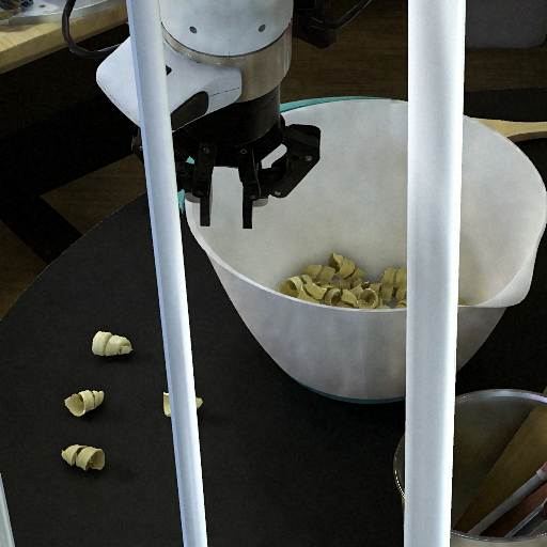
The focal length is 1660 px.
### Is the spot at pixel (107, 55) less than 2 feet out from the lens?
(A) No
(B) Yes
(A) No

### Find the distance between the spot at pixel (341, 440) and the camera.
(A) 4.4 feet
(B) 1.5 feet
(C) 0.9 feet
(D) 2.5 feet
(A) 4.4 feet

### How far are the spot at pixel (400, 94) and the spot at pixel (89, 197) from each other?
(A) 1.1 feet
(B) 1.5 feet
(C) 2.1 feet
(C) 2.1 feet

